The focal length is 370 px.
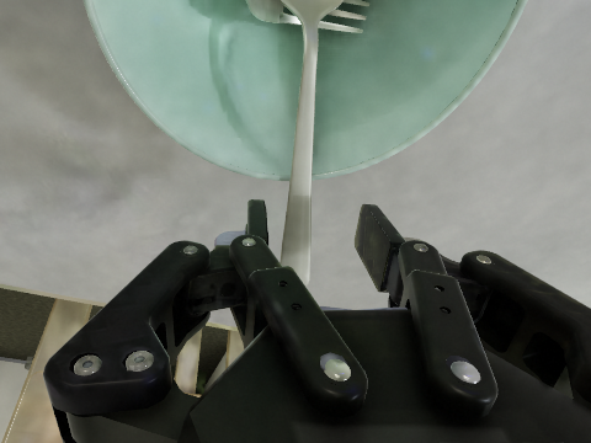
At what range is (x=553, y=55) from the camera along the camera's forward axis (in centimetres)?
22.8

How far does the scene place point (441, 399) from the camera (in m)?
0.074

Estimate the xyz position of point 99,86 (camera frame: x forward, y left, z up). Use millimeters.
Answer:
(207, 115, 78)

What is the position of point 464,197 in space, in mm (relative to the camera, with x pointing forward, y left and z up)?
(292, -124, 18)

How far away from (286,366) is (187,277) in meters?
0.041

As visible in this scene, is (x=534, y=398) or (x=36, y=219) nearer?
(x=534, y=398)

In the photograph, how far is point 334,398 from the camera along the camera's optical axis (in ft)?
0.223

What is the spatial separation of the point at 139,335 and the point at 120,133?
18.6 centimetres

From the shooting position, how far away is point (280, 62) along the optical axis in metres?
0.199

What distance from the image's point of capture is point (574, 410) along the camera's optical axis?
8.0cm

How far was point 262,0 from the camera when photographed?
0.160 m

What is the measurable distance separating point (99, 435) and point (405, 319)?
0.075 meters

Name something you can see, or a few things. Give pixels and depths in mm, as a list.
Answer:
- utensil (296, 211): 171 mm

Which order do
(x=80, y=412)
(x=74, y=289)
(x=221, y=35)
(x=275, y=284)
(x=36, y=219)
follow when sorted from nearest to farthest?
(x=80, y=412)
(x=275, y=284)
(x=221, y=35)
(x=36, y=219)
(x=74, y=289)

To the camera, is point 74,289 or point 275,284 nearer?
point 275,284

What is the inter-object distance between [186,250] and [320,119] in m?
0.113

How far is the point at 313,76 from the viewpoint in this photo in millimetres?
158

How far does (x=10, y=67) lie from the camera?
0.638ft
